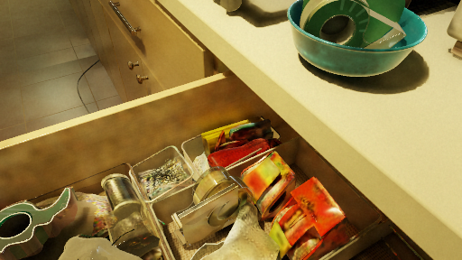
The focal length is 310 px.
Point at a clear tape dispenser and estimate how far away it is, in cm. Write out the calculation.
Pixel: (237, 192)
Opposite edges: (178, 240), (247, 186)
Span in the image = √((247 - 178)² + (240 - 186)²) = 88 px
Physical span ≈ 10.5 cm
Distance = focal length · physical span / span in the image = 310 · 10.5 / 88 = 37.0 cm
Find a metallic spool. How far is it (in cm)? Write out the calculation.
Pixel: (116, 190)
Opposite edges: (106, 195), (131, 183)
Span in the image = √((131 - 106)² + (195 - 183)²) = 28 px
Physical span ≈ 3.4 cm
Distance = focal length · physical span / span in the image = 310 · 3.4 / 28 = 37.6 cm
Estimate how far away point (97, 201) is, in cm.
37.6
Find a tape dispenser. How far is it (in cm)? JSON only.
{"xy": [32, 234], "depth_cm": 28.8}
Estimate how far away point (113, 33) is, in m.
1.05
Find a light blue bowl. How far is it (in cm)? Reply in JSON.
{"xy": [346, 66], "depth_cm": 25.4}
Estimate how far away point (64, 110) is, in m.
1.67
